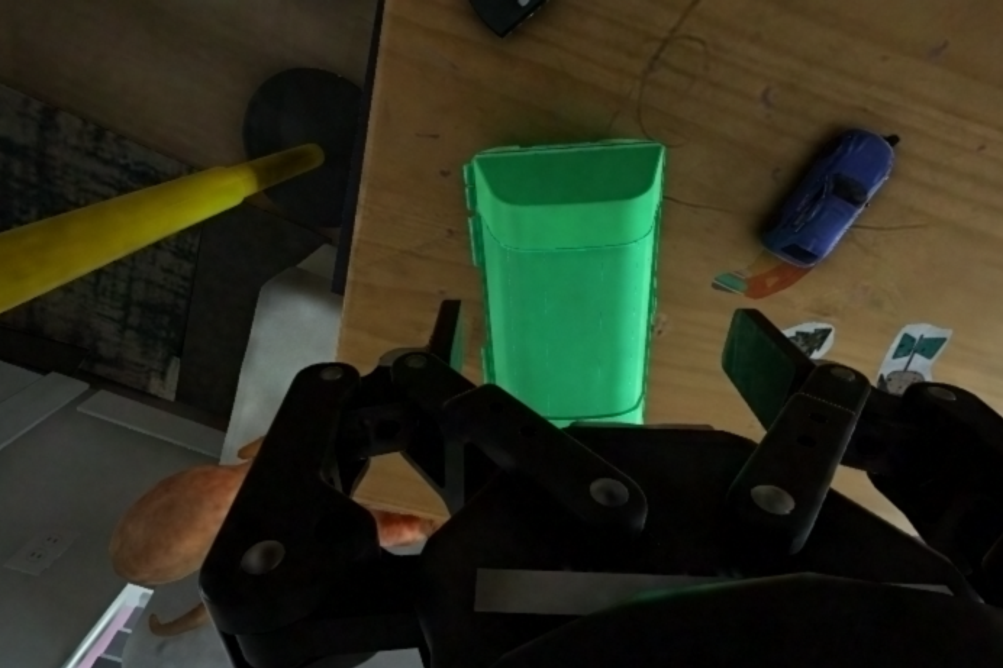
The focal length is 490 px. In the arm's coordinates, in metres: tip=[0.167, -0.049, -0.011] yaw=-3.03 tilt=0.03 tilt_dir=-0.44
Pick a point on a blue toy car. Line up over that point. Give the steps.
Blue toy car: pixel (810, 226)
Going straight down, the gripper lands at: (583, 290)
Error right in the image ≈ 0.121 m
Error up in the image ≈ 0.010 m
Image right, in the arm's axes = (cos(yaw), sin(yaw)) = (cos(-3.03), sin(-3.03)) = (-0.994, -0.111)
Image up, in the arm's axes = (-sin(yaw), cos(yaw)) = (0.111, -0.994)
Move = error right × image right + error up × image up = 0.121 × (-0.994, -0.111) + 0.010 × (0.111, -0.994) = (-0.119, -0.023) m
New position = tip + move = (0.167, -0.049) + (-0.119, -0.023) = (0.048, -0.072) m
Distance to move = √((-0.119)² + (-0.023)²) = 0.121 m
Lined up to begin with (within 0.02 m)? 0.121 ≥ 0.02, so no
